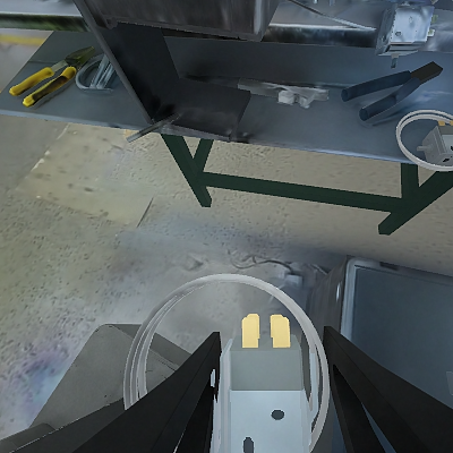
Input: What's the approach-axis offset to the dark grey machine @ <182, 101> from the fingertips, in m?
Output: 0.281
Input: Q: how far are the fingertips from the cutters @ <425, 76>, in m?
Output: 0.397
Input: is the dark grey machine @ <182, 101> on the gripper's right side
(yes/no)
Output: No.
